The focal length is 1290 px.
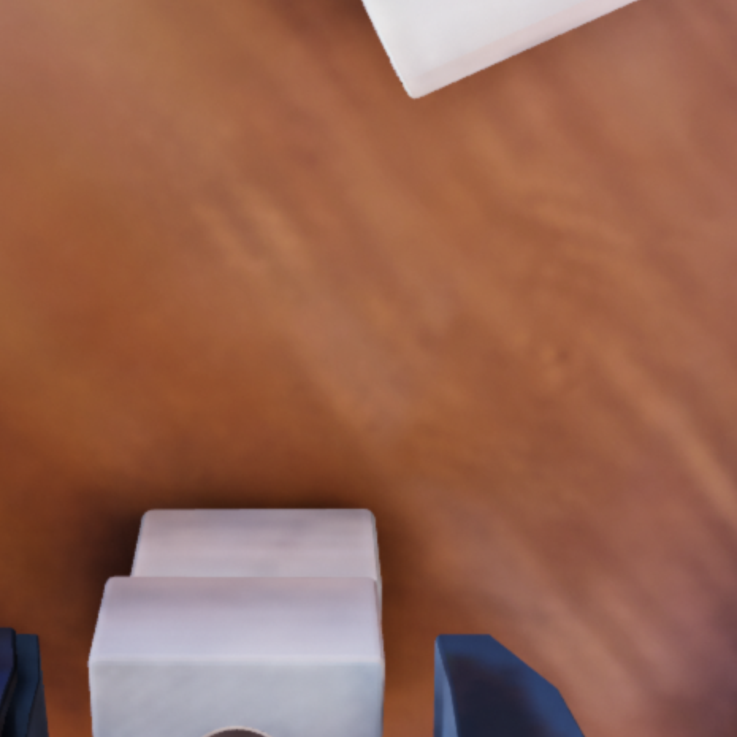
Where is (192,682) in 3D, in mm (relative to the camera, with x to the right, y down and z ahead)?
(-19, 33, 140)

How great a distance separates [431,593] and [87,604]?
0.147 ft

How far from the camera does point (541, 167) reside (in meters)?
0.148

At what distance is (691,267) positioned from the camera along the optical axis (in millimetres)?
155

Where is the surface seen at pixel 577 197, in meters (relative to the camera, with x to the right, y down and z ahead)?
(0.024, -0.020, 0.150)

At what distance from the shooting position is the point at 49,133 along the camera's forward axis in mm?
143

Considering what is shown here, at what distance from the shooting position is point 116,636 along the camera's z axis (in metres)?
0.142

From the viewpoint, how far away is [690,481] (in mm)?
168

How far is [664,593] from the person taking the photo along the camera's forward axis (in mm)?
176

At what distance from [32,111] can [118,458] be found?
4.6 cm

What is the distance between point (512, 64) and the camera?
0.142 m

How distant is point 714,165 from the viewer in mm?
149

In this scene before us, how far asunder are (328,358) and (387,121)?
3.1cm

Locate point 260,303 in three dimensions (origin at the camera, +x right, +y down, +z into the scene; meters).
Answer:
(-0.013, -0.008, 0.154)

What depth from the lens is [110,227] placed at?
5.85 inches
